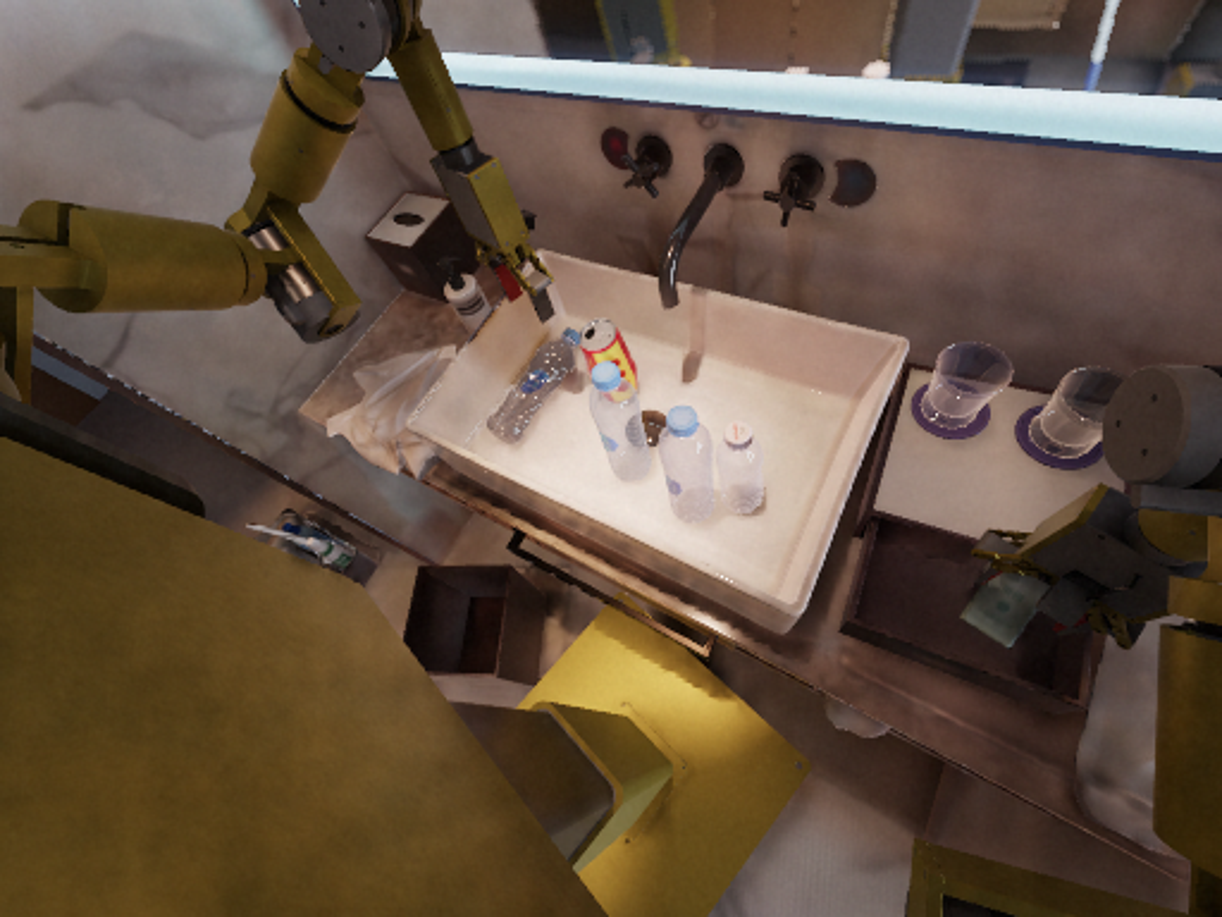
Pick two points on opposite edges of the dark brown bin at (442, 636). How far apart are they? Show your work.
Physical size ≈ 36.4 cm
Edges: (406, 620), (543, 627)
Size in pixels = √((543 - 406)² + (627 - 620)²) = 137 px
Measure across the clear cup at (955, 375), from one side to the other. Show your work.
Physical size ≈ 7.5 cm
Edges: (938, 358), (985, 405)
Size in pixels = √((985 - 938)² + (405 - 358)²) = 66 px
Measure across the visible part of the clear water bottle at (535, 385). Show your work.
Physical size ≈ 20.6 cm
Edges: (498, 436), (570, 339)
Size in pixels = √((570 - 498)² + (436 - 339)²) = 121 px
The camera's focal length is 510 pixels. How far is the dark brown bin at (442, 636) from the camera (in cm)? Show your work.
Depth = focal length · physical size / size in pixels = 510 · 36.4 / 137 = 135.5 cm
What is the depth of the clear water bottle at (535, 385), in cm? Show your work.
Depth = focal length · physical size / size in pixels = 510 · 20.6 / 121 = 86.8 cm
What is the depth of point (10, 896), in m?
0.094
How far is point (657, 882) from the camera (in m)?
0.921
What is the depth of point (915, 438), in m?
0.649
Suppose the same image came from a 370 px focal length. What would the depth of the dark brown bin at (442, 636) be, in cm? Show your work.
Depth = focal length · physical size / size in pixels = 370 · 36.4 / 137 = 98.3 cm
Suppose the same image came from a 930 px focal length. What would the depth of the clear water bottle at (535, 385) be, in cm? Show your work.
Depth = focal length · physical size / size in pixels = 930 · 20.6 / 121 = 158.3 cm
